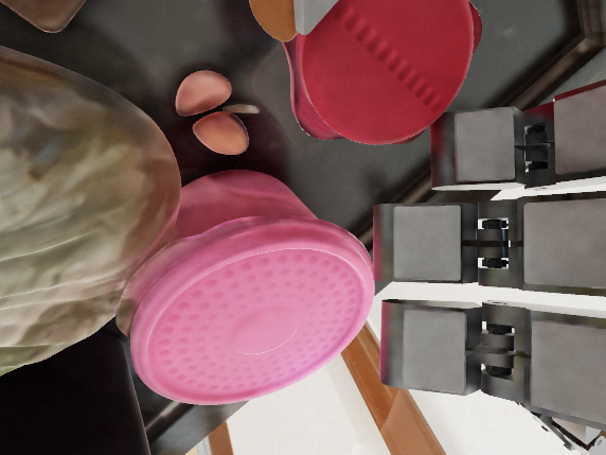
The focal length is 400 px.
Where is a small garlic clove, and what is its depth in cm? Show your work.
Location: (208, 87)
Edge pixels: (175, 99), (229, 81)
Apparent size = sqrt((229 - 175)^2 + (99 - 81)^2) = 57 px
Physical size: about 2.9 cm
Depth = focal length * physical size / apparent size = 400 * 2.9 / 57 = 20.4 cm
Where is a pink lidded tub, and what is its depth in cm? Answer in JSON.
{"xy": [209, 209], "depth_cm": 21.0}
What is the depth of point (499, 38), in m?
0.269
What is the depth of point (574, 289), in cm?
12.2
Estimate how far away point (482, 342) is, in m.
0.139
